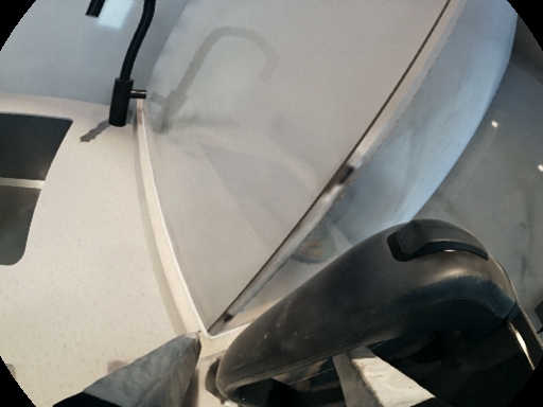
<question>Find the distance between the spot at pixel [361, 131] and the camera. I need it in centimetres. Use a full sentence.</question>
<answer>The z-distance from the camera to the spot at pixel [361, 131] is 7.9 centimetres.</answer>
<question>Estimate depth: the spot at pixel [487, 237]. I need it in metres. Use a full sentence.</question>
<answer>Seen from the camera, the spot at pixel [487, 237] lies at a depth of 0.264 metres.</answer>
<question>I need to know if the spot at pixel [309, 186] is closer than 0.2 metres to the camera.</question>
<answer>yes</answer>
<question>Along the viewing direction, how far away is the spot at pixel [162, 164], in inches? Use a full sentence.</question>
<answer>The distance from the camera to the spot at pixel [162, 164] is 9.9 inches.</answer>
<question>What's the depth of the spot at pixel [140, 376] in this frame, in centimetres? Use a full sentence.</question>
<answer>The z-distance from the camera to the spot at pixel [140, 376] is 3.8 centimetres.</answer>
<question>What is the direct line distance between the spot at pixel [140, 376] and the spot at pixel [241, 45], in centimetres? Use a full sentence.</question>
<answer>A straight line from the spot at pixel [140, 376] to the spot at pixel [241, 45] would be 21.3 centimetres long.</answer>
